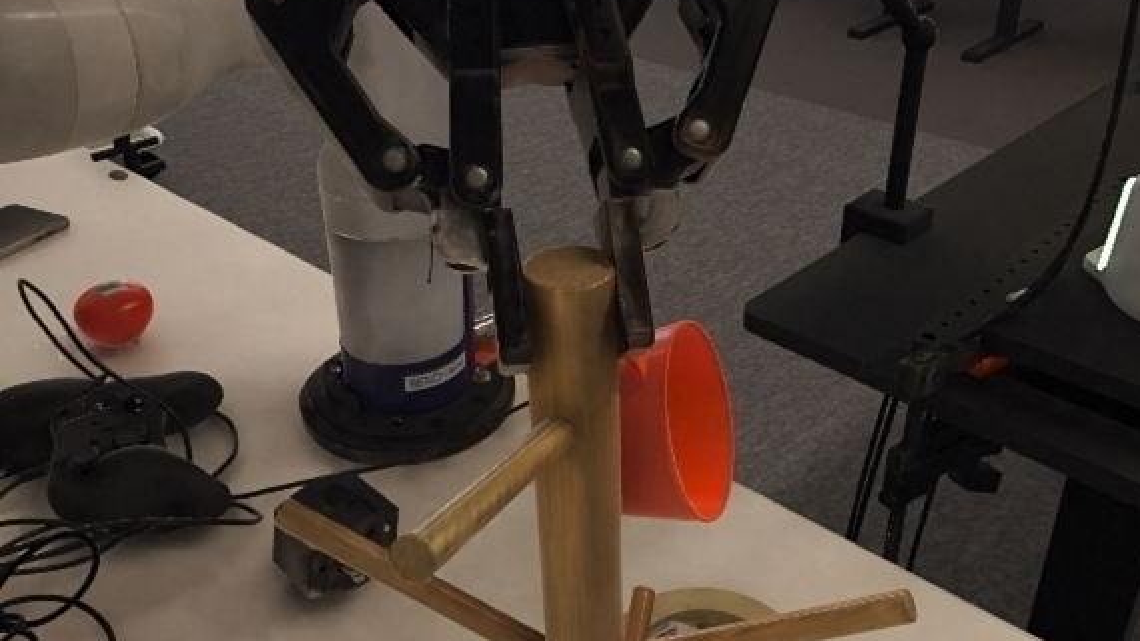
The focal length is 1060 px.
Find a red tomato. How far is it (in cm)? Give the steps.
Pixel: (120, 300)
Edge pixels: (112, 280), (112, 347)
Size in the image = 347 − 280 = 67 px
Actual size ≈ 5.6 cm
Depth = focal length × actual size / size in the image = 1060 × 5.6 / 67 = 88.6 cm
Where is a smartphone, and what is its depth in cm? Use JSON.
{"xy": [28, 224], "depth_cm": 107.4}
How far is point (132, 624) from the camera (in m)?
0.622
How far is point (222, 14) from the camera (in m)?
0.594
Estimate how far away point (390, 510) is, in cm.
64.5
